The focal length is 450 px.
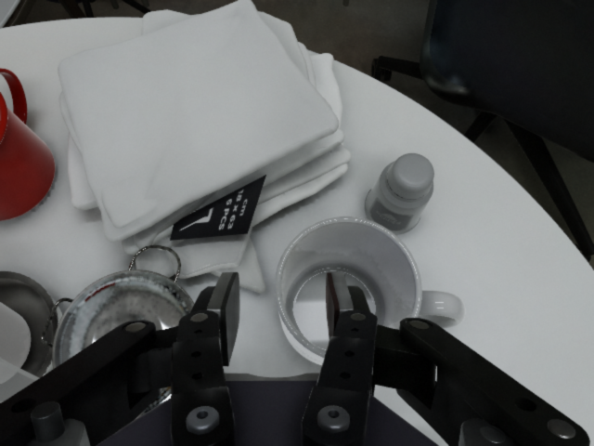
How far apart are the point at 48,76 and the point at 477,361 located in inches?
17.16

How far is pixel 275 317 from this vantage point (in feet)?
1.117

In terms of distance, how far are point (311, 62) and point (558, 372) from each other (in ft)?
1.005

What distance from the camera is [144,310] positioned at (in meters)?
0.290

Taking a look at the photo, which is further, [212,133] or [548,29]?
[548,29]

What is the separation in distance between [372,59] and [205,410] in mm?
1322

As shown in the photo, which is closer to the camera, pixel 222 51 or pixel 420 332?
pixel 420 332

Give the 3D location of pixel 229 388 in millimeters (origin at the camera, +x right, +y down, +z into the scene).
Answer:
(-16, 41, 110)

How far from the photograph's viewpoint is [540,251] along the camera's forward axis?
0.359m

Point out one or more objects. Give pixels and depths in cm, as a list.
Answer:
- folded cloth (189, 78): 32.0 cm

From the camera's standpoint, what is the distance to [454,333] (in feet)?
1.107

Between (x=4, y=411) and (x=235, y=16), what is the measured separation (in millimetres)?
306

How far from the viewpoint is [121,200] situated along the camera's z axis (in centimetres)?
30.8

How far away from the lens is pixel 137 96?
323 millimetres

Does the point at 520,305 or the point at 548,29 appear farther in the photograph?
the point at 548,29

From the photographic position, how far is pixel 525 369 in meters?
0.329

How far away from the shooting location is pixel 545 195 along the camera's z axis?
1.152m

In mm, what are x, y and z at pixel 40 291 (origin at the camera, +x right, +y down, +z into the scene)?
(-184, 49, 322)
